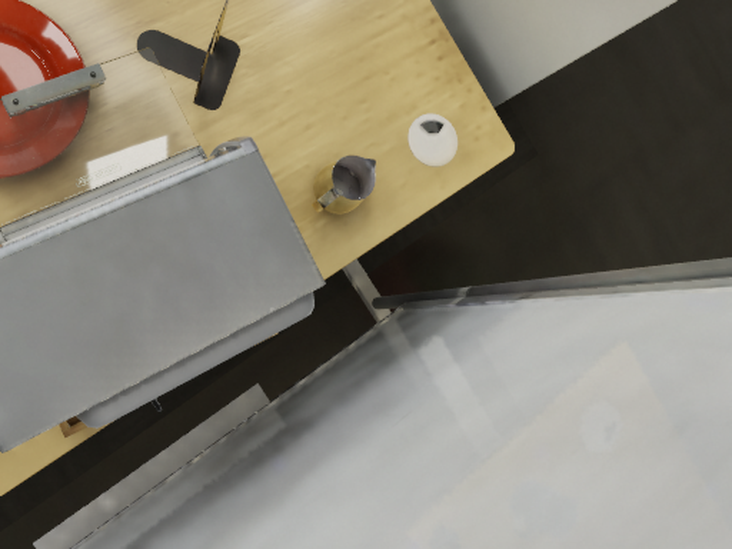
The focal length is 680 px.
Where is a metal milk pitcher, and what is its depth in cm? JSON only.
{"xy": [343, 177], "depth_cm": 108.9}
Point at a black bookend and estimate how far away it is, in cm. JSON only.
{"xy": [196, 67], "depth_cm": 102.6}
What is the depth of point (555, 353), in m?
0.84
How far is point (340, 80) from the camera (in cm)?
110.5
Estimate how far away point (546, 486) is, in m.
0.59
